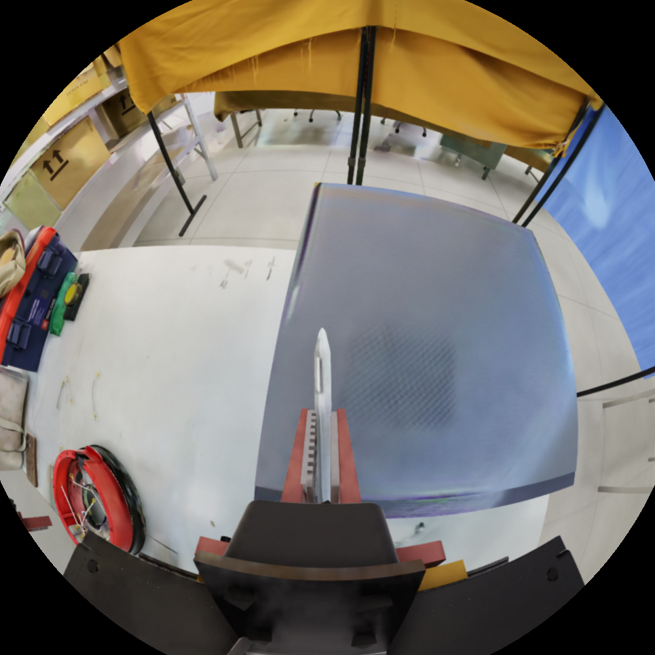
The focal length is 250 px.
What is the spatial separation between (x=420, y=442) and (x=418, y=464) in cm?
1.9

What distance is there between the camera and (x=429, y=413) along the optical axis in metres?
0.188

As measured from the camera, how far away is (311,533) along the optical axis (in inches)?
1.04

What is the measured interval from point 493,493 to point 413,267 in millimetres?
241

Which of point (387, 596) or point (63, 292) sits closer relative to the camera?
point (387, 596)

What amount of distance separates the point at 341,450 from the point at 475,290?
0.231 metres

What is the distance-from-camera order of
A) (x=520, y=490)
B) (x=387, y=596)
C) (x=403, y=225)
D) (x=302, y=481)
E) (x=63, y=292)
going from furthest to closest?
(x=63, y=292), (x=403, y=225), (x=520, y=490), (x=302, y=481), (x=387, y=596)

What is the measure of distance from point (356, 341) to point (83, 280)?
28.98 inches

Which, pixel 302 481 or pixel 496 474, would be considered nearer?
pixel 302 481

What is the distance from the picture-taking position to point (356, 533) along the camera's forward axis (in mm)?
26

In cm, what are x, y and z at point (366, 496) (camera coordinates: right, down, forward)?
(3.1, 13.3, 16.3)

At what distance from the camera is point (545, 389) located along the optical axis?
189mm

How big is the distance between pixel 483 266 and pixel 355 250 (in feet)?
0.508

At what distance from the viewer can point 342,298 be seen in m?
0.230

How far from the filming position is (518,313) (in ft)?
0.737

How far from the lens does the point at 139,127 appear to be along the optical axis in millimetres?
782

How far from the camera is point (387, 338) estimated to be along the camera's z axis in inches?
8.45

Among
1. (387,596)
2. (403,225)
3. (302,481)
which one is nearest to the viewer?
(387,596)

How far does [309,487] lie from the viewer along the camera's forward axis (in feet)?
0.241

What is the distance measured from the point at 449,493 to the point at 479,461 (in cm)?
4.0

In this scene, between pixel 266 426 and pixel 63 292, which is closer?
pixel 266 426

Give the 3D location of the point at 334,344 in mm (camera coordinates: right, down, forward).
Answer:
(6, 15, 213)

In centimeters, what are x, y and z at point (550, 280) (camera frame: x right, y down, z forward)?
(31.5, -6.9, 24.6)
